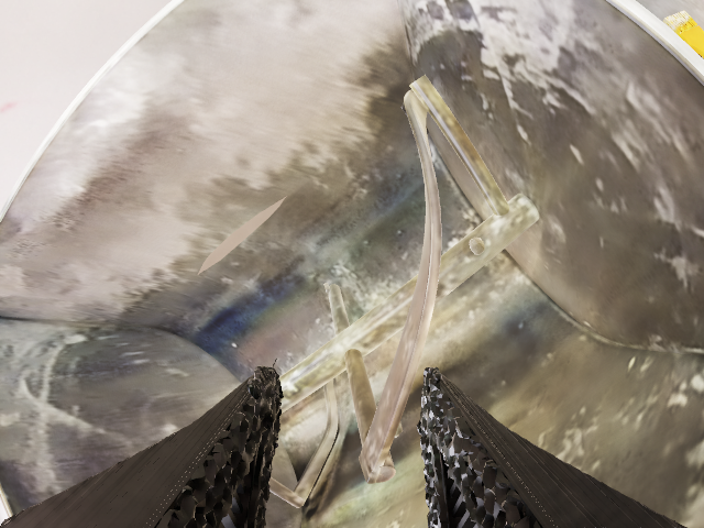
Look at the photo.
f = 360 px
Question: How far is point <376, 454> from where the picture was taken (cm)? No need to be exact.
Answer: 19cm

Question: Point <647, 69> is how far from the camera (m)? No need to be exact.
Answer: 0.10m

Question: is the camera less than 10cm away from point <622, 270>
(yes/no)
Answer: no

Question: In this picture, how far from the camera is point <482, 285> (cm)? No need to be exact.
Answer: 49cm

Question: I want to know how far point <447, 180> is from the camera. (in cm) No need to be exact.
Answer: 49cm

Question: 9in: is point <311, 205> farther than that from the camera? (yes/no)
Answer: yes

